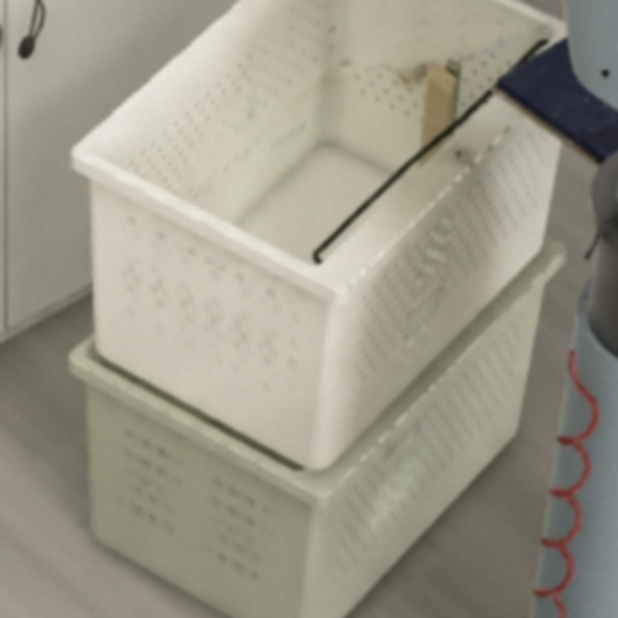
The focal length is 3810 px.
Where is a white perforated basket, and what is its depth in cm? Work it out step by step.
Pixel: (287, 291)
Endpoints: (189, 45), (467, 323)
Apparent span = √((467 - 189)² + (323 - 45)²) = 393 px
Physical span ≈ 46.5 cm
Distance = focal length · physical span / apparent span = 3810 · 46.5 / 393 = 450.8 cm
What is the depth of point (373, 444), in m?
4.351
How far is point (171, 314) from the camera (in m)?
4.308
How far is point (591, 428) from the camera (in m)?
3.770
